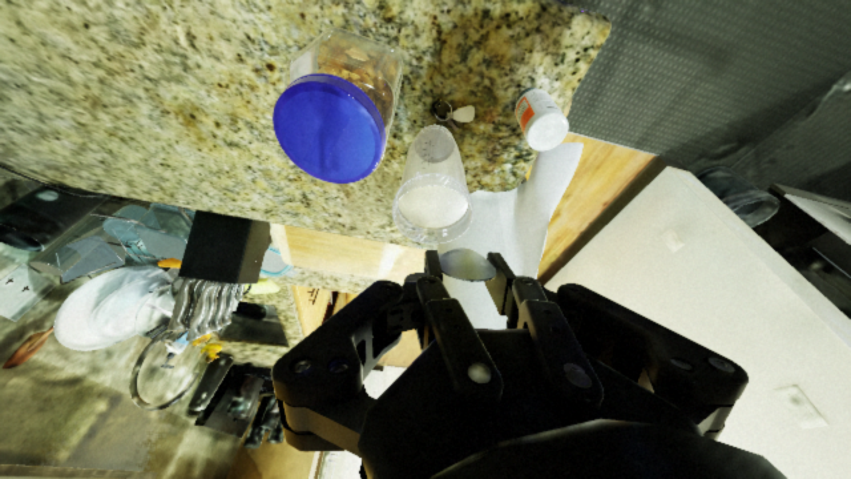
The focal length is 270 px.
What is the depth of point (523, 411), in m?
0.066
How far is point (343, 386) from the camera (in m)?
0.071
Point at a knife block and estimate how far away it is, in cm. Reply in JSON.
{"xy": [228, 257], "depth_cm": 64.1}
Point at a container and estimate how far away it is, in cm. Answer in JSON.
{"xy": [325, 53], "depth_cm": 27.9}
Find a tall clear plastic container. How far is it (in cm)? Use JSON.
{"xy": [428, 166], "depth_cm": 33.6}
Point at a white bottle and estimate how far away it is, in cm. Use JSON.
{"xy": [544, 128], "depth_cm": 34.0}
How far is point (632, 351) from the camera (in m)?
0.107
